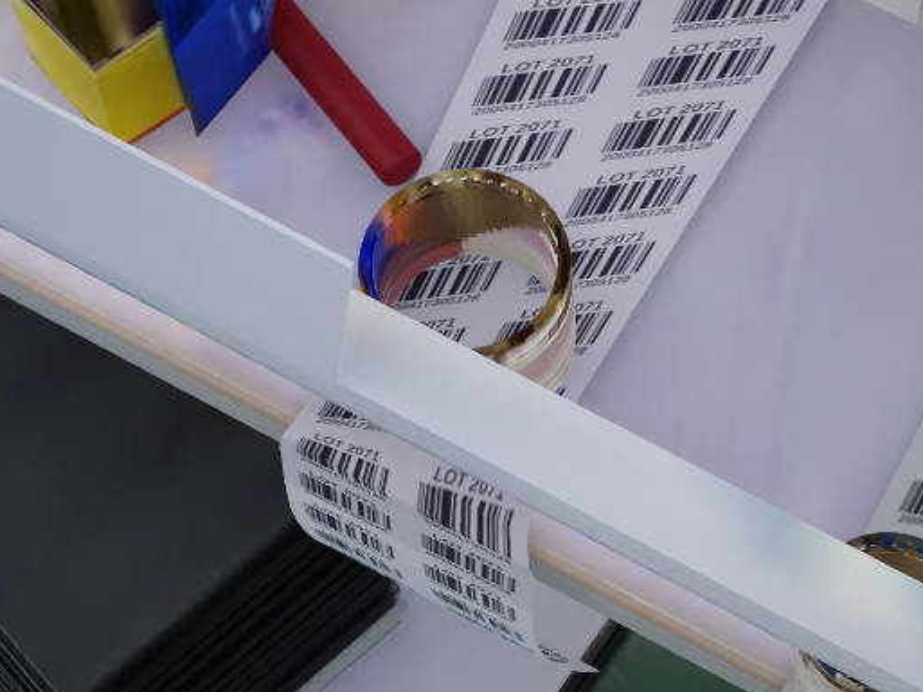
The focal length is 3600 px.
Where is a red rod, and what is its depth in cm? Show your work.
Position in the image: (398, 150)
Endpoints: (320, 108), (357, 77)
Size in the image = sqrt((357 - 320)**2 + (108 - 77)**2) = 48 px
Real size ~ 1.8 cm
Depth = focal length * real size / size in the image = 3600 * 1.8 / 48 = 135.0 cm
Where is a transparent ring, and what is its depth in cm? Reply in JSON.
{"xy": [497, 223], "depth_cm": 128.6}
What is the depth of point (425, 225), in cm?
128.3
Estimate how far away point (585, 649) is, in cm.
185.4
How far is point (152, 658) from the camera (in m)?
1.685
